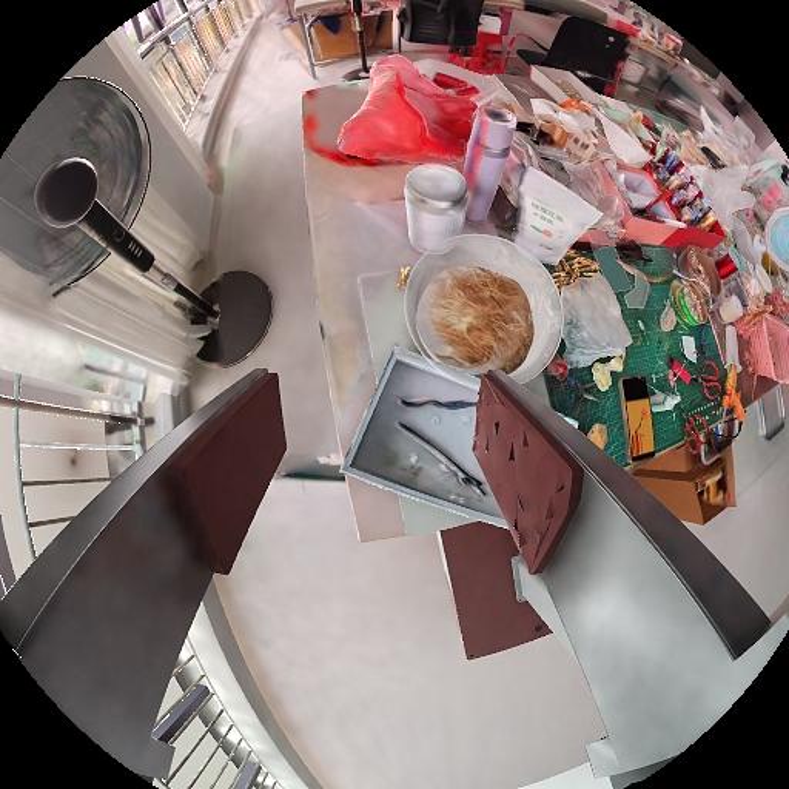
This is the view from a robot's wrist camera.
To land the fingertips on the pale grey box tray at pixel [419, 476], translate the gripper 5.6 centimeters right, 25.8 centimeters down and 33.0 centimeters forward.
Taken left-right from the claw, the point at [441, 406] is located 9.2 centimeters right.
In the gripper's forward direction, the gap from the tips to the point at [441, 406] measures 37.7 centimeters.
The left-right offset of the point at [500, 358] with respect to the end effector is 17.8 centimeters right.
